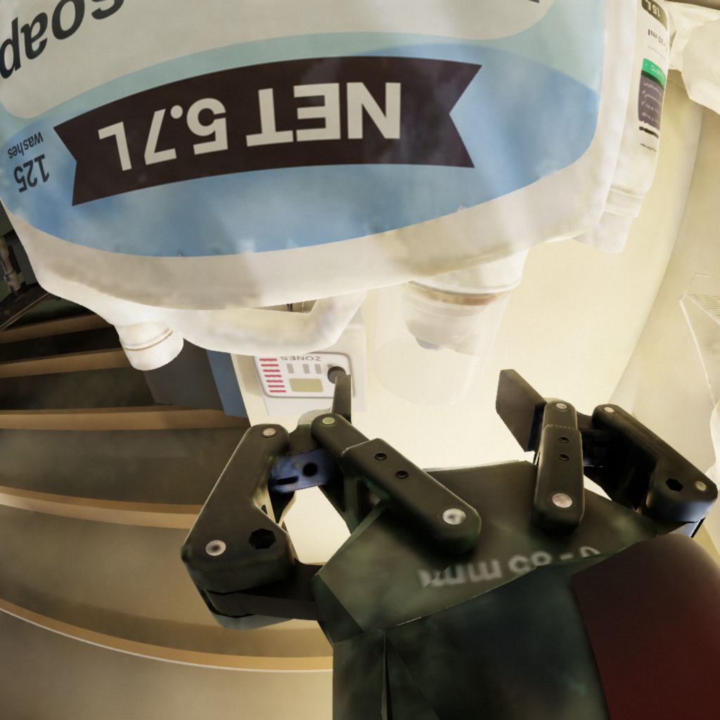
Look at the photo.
[request] Give the depth of the spot at <91, 650> relative to the camera. (Unit: centimetres)
[reply] 84.6cm
[request] distance from the spot at <491, 513> to the spot at <275, 693>? (Unit: centimetres)
[reply] 137.8cm
[request] What is the Euclidean distance between the spot at <88, 271> and the spot at <289, 629>? (Unit: centimetres)
[reply] 140.2cm
[request] Find the distance between the spot at <468, 524> and the spot at <91, 650>. (Unit: centimetres)
[reply] 174.3cm
[request] Which is farther out, the spot at <275, 693> or the spot at <468, 524>?
[reply] the spot at <275, 693>
